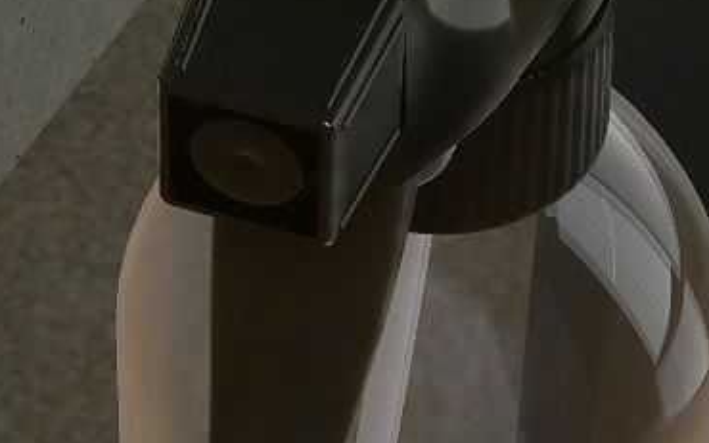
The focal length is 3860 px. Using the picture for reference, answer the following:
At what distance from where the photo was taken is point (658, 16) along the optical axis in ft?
2.16

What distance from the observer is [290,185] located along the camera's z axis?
29.2cm

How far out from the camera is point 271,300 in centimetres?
32.1

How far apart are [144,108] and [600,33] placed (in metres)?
1.36

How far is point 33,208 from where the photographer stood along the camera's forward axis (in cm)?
165.9

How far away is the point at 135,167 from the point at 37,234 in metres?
0.06

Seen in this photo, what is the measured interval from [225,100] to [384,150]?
0.062 ft

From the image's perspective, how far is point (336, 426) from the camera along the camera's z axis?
1.072 ft

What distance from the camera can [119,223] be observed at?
1.65 m

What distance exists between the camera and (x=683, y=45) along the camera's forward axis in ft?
2.17

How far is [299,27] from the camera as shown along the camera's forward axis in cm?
29.1

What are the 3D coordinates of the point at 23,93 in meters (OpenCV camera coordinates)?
(-0.142, -0.055, 1.653)

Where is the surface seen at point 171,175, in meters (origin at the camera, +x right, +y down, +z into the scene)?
(-0.014, -0.004, 0.296)

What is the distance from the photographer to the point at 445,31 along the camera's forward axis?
0.999 ft

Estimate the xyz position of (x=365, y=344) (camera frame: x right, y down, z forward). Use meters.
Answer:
(0.001, 0.010, 0.322)
